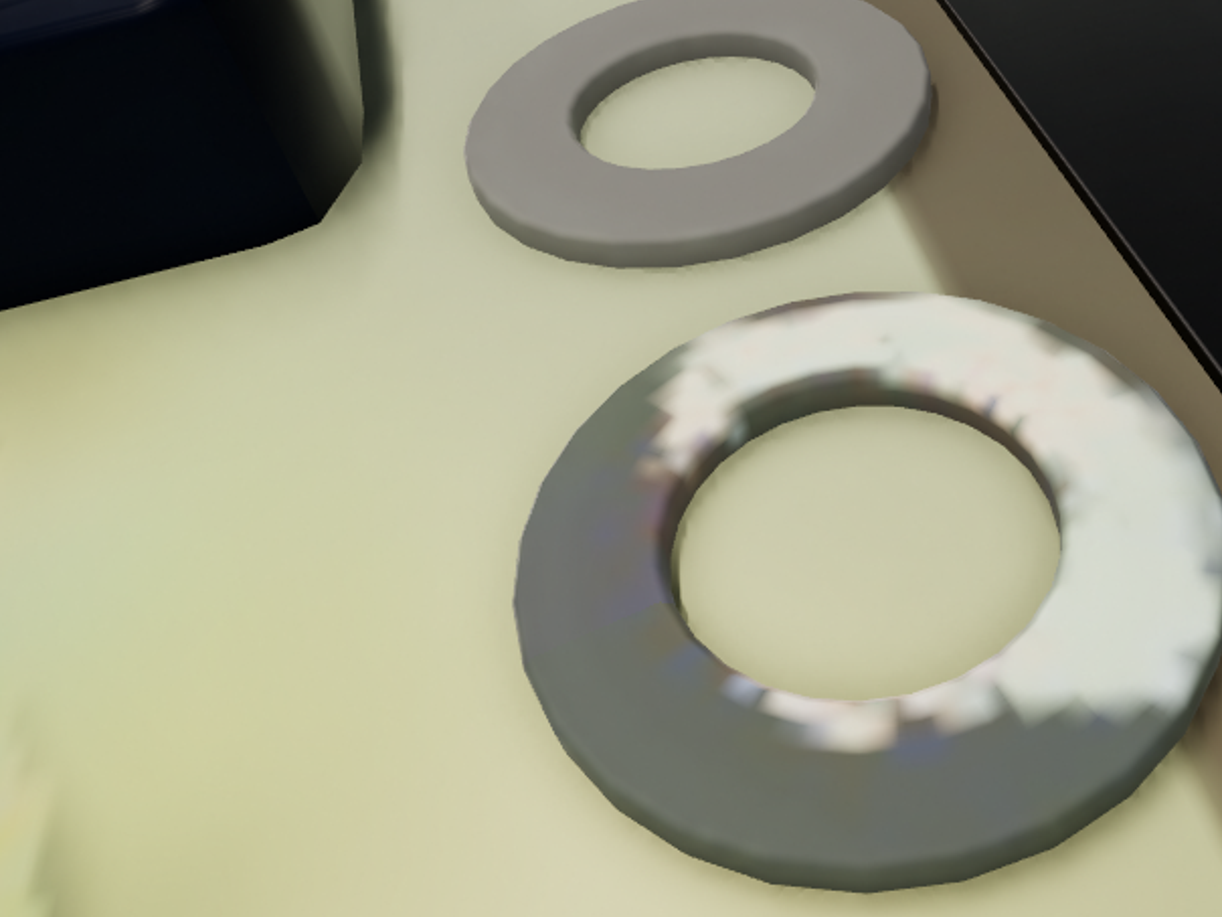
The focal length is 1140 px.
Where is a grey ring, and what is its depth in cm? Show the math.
Position in the image: (537, 195)
Edges: (465, 166), (930, 84)
Apparent size = sqrt((930 - 465)^2 + (166 - 84)^2) = 472 px
Actual size ≈ 5.6 cm
Depth = focal length * actual size / apparent size = 1140 * 5.6 / 472 = 13.5 cm
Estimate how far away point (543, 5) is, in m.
0.173
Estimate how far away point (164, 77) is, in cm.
12.3
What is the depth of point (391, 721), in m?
0.090
